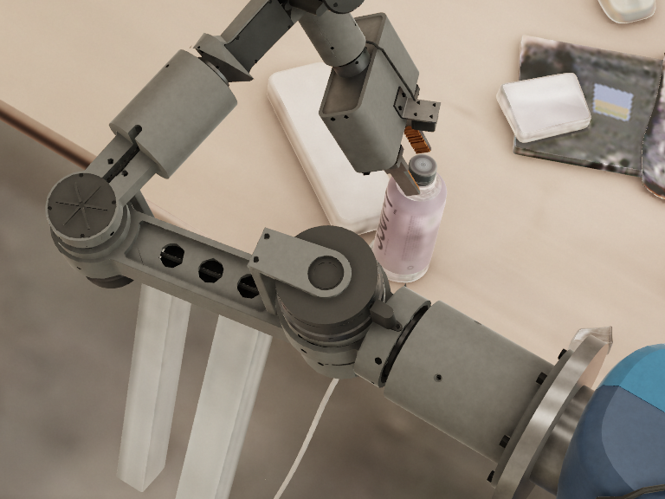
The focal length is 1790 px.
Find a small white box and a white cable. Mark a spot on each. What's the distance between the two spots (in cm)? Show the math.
Small white box: at (527, 106), depth ≈ 209.2 cm
White cable: at (310, 431), depth ≈ 206.8 cm
Gap across the image ≈ 45.4 cm
Depth gap = 209.2 - 206.8 = 2.4 cm
Total distance = √(gap across the image² + depth gap²) = √(45.4² + 2.4²) = 45.5 cm
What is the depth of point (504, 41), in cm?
219.7
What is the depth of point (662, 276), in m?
2.01
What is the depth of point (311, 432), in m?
2.07
